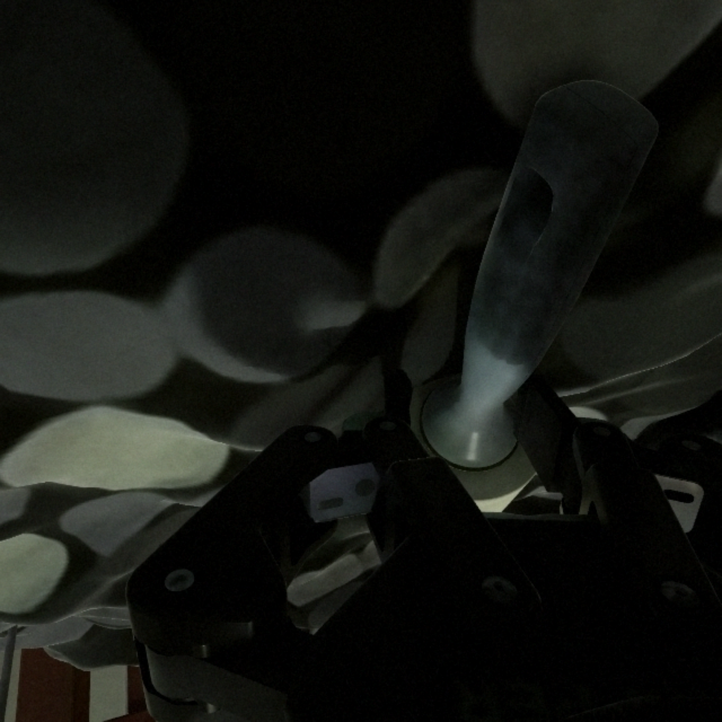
What depth would a depth sensor at the camera report for the point at (669,336)? Measure in centimeters. Round it.
Answer:
About 19 centimetres
What depth would a depth sensor at the camera report for the point at (56,703)? Measure in centimeters. Round it.
Answer:
About 64 centimetres
What depth would a depth sensor at the camera report for the point at (716,43)? Measure in centimeters. Round it.
Answer:
About 10 centimetres
What depth would a depth sensor at the camera report for the point at (549,632)? Measure in centimeters. Round it.
Answer:
About 7 centimetres
What depth would a depth sensor at the camera report for the point at (24,502)? Measure in centimeters. Round it.
Answer:
About 22 centimetres
What depth would a depth sensor at the camera report for the point at (271,690)? Measure in centimeters. Round it.
Answer:
About 7 centimetres
